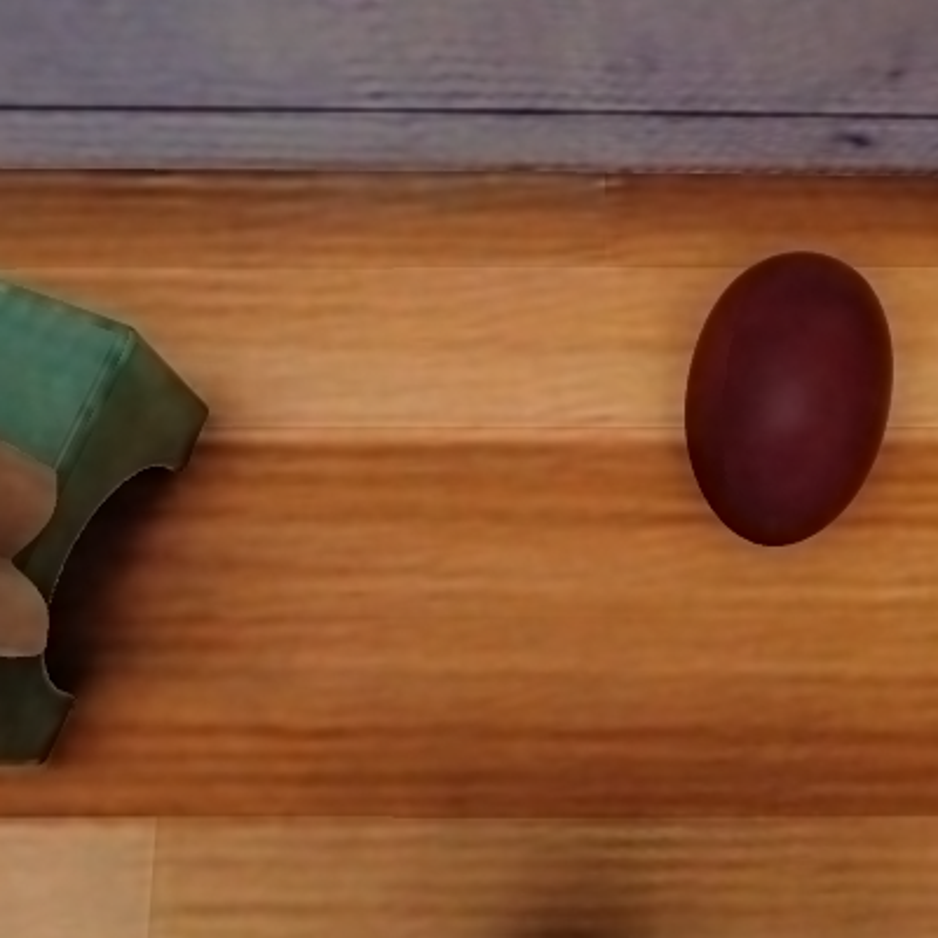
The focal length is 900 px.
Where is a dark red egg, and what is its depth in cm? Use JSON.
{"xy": [782, 336], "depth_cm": 13.4}
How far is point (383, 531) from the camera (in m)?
0.143
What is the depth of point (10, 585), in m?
0.105
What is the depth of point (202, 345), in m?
0.149
